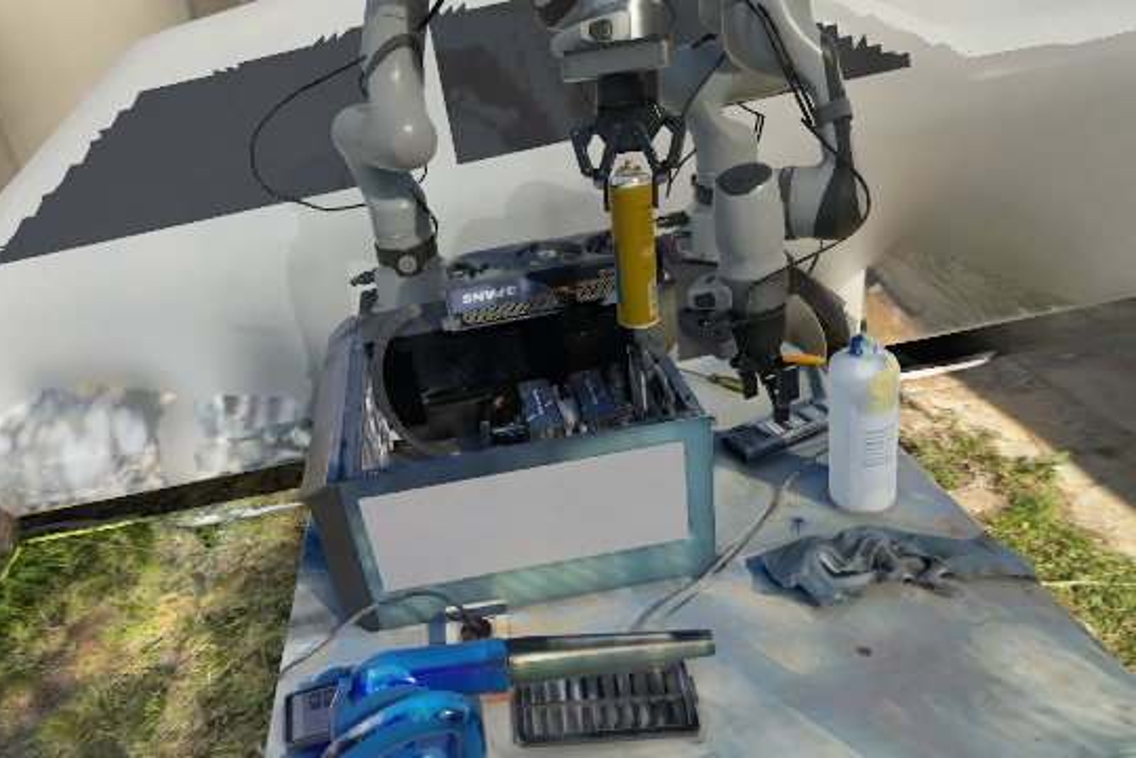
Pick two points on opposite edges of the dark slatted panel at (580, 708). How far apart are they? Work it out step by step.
Actual span ~ 18.6 cm
Edges: (517, 715), (693, 697)
Span in pixels = sqrt((693 - 517)**2 + (715 - 697)**2) = 177 px
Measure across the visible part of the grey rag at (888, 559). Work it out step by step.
Actual span ~ 26.5 cm
Edges: (772, 574), (1009, 545)
Span in pixels = sqrt((1009 - 772)**2 + (574 - 545)**2) = 239 px
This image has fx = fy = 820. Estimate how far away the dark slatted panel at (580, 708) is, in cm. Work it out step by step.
Distance from the camera = focal length * actual span / span in pixels = 820 * 18.6 / 177 = 86.2 cm
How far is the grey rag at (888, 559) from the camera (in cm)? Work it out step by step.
Distance from the camera = focal length * actual span / span in pixels = 820 * 26.5 / 239 = 90.9 cm
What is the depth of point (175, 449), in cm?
221.2
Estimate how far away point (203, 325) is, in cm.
204.2
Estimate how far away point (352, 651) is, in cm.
101.6
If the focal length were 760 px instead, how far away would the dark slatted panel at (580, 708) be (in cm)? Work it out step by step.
Distance from the camera = focal length * actual span / span in pixels = 760 * 18.6 / 177 = 79.9 cm
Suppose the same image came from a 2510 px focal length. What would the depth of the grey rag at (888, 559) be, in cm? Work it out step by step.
Distance from the camera = focal length * actual span / span in pixels = 2510 * 26.5 / 239 = 278.3 cm
